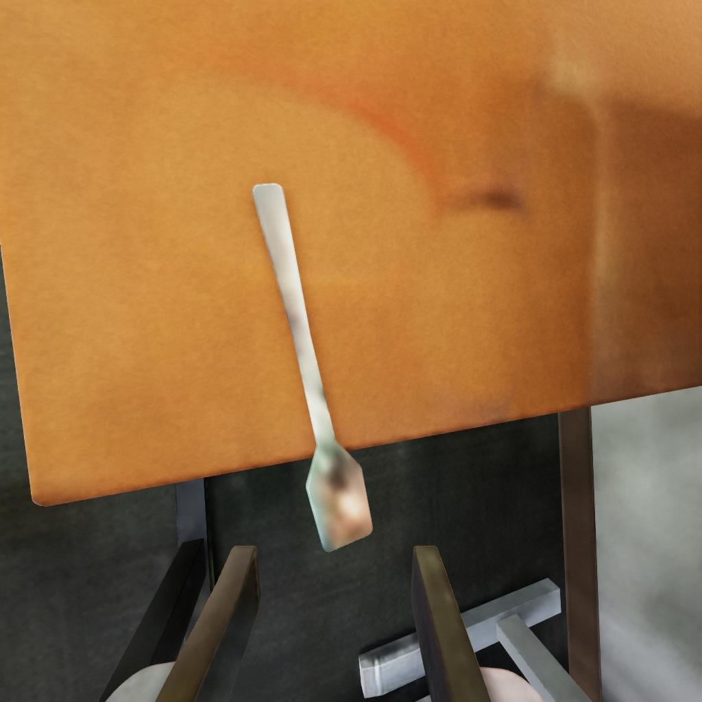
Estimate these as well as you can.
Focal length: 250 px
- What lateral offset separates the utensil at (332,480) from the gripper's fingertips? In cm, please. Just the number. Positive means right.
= -0.3
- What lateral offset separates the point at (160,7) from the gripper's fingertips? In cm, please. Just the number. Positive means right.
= -6.1
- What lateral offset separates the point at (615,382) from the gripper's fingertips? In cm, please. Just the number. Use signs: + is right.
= 16.0
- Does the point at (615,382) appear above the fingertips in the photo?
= yes
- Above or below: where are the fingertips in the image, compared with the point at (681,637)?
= above
